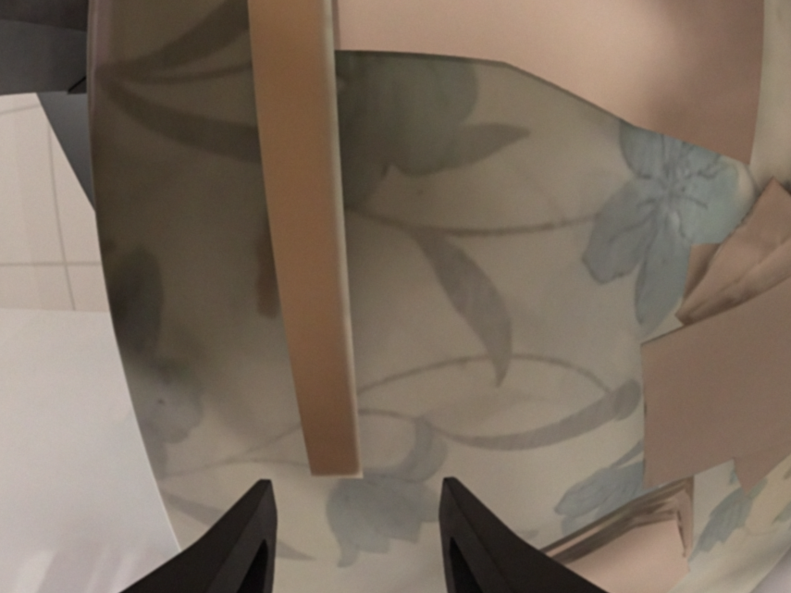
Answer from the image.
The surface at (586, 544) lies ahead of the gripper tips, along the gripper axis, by 7.1 cm.
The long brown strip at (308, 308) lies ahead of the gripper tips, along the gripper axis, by 7.0 cm.
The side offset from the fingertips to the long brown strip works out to 1.7 cm to the left.
